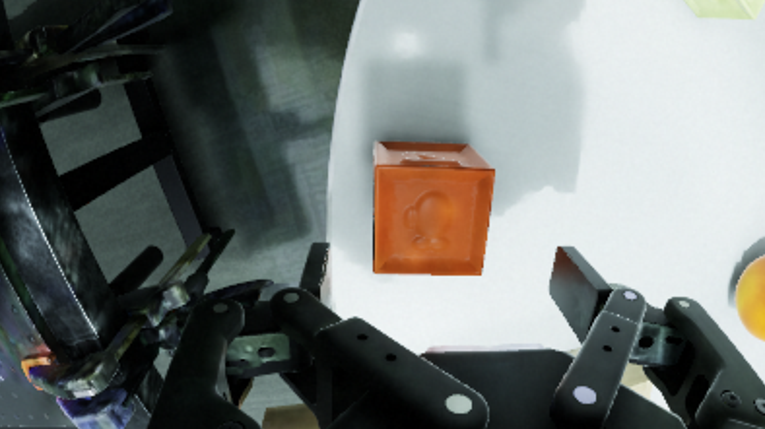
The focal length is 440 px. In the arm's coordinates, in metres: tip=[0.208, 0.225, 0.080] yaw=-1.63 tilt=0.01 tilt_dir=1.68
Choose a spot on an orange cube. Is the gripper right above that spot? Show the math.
Orange cube: pixel (443, 202)
Going straight down, the gripper lands at: (431, 224)
Offset right in the image ≈ 0.004 m
Offset up in the image ≈ 0.010 m
Image right, in the arm's axes = (cos(yaw), sin(yaw)) = (cos(-1.63), sin(-1.63)) = (-0.059, -0.998)
Image up, in the arm's axes = (-sin(yaw), cos(yaw)) = (0.998, -0.059)
Move = offset right × image right + offset up × image up = 0.004 × (-0.059, -0.998) + 0.010 × (0.998, -0.059) = (0.010, -0.005) m
New position = tip + move = (0.208, 0.225) + (0.010, -0.005) = (0.218, 0.220) m
Length of the move = √(0.010² + (-0.005)²) = 0.011 m
Lined up (within 0.02 m)? 0.011 < 0.02, so yes
